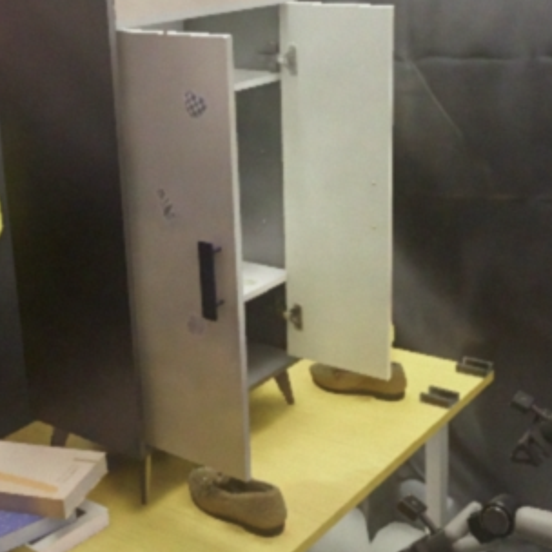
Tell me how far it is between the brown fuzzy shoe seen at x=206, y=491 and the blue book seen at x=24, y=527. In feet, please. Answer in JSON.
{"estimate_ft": 1}
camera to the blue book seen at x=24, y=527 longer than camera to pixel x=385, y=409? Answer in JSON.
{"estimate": false}
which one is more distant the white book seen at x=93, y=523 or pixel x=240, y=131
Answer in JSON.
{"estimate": "pixel x=240, y=131"}
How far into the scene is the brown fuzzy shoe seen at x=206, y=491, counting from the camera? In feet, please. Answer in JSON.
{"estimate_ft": 7}
